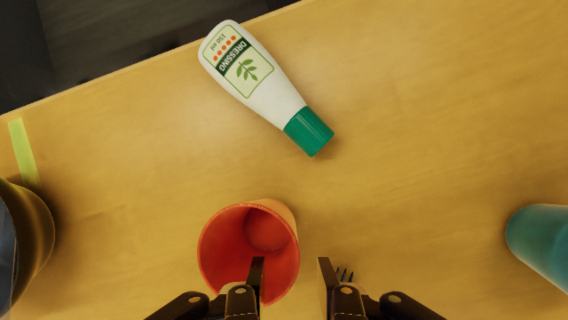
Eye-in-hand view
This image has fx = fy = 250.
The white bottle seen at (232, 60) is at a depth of 22.7 cm.
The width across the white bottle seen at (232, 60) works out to 5.1 cm.
